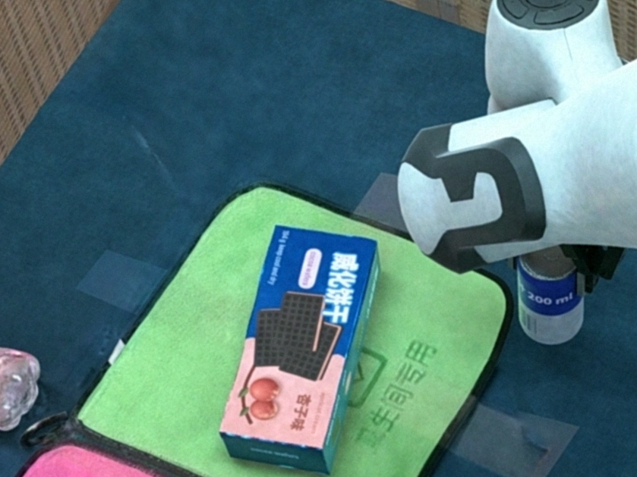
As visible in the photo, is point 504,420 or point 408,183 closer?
point 408,183

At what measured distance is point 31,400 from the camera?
5.466ft

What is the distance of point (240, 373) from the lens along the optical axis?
1619 mm

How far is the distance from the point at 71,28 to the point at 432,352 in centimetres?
118.5

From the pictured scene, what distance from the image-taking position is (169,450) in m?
1.641

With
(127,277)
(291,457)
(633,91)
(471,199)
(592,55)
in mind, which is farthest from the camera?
(127,277)

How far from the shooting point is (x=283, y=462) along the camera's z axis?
1612mm

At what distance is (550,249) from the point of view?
1.553 metres

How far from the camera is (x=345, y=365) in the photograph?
1613 mm

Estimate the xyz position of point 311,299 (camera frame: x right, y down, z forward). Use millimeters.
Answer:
(-6, 52, 1652)

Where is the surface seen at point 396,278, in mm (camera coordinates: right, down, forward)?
(69, 36, 1718)

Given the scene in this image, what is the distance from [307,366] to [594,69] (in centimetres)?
45.2

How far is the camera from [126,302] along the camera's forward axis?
1.734 m

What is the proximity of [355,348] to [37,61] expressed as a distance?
1.101m

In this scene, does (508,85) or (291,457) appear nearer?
(508,85)

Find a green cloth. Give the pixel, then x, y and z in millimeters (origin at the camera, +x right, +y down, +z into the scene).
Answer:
[177, 334], at (-124, 85, 1706)

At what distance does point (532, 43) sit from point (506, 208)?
19.8cm

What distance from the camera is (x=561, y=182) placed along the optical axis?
1.073m
